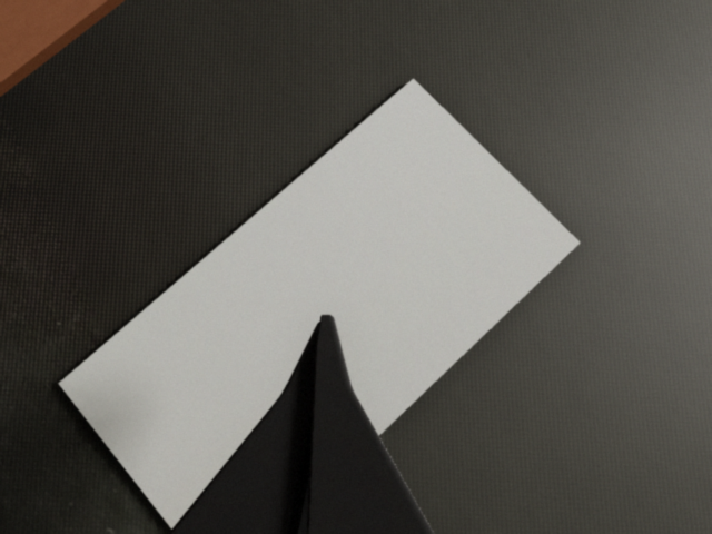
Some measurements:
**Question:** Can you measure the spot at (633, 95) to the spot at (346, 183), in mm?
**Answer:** ~136 millimeters

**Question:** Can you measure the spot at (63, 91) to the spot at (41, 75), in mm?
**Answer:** ~14 millimeters

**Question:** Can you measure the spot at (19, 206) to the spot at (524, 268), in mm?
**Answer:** ~220 millimeters

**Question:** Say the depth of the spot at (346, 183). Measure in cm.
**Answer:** ~19.4 centimeters

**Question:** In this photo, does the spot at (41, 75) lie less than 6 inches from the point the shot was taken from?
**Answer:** no

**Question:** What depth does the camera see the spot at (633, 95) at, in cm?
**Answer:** ~20.4 centimeters

